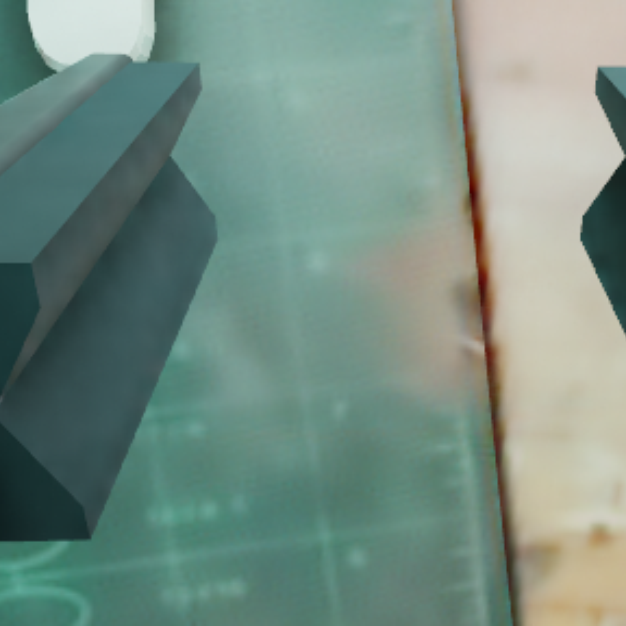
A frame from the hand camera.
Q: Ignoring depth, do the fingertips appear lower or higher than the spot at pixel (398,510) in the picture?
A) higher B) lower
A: A)
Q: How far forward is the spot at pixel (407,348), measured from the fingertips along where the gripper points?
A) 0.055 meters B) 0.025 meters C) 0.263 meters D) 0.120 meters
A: B)
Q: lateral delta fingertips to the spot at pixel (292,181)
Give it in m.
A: 0.017 meters left
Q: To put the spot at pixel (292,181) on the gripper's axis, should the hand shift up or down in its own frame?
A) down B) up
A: A)
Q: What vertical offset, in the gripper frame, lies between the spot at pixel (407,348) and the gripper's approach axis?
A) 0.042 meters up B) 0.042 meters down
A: B)
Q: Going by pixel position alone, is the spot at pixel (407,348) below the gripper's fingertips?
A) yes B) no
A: A)
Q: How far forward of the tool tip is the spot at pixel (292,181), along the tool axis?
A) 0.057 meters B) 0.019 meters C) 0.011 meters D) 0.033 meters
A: D)
